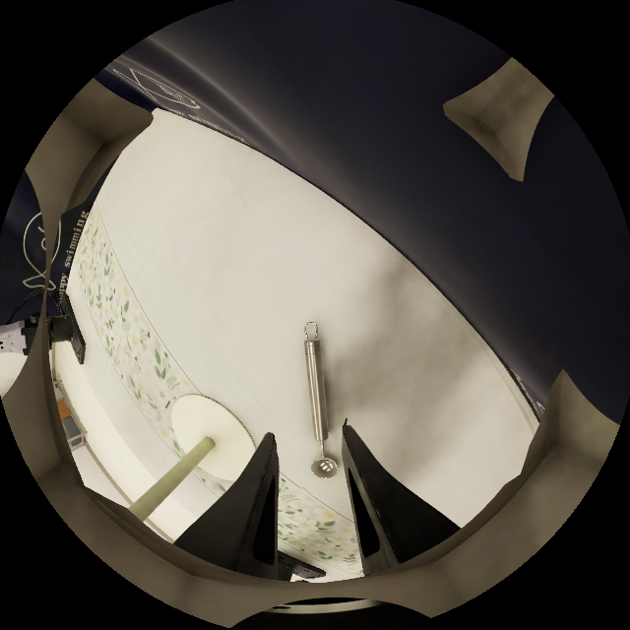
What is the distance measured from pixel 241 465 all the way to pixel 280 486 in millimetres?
60

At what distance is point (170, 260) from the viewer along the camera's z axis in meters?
0.242

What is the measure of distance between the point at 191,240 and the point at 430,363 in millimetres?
299

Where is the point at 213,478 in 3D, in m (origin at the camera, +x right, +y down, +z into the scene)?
(-0.161, 0.258, 0.261)

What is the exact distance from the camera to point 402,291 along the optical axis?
0.196m

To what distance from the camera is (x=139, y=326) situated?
10.32 inches

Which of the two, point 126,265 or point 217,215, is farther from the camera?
point 126,265

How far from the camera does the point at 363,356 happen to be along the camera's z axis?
8.13 inches

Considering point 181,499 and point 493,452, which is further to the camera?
point 181,499

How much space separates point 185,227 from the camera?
234mm

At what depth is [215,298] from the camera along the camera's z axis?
0.760 feet

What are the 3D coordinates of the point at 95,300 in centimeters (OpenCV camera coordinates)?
(-43.2, -2.8, 29.0)

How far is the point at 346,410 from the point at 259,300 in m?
0.143

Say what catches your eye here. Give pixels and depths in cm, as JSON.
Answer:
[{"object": "white utensil rack", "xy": [212, 429], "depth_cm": 24.4}, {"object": "steel kitchen utensil", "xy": [312, 360], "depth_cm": 20.0}]

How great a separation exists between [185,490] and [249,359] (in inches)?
13.46

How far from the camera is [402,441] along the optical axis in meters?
0.205

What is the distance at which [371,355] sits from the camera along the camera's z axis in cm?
20.5

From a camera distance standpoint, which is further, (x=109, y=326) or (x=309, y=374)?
(x=109, y=326)
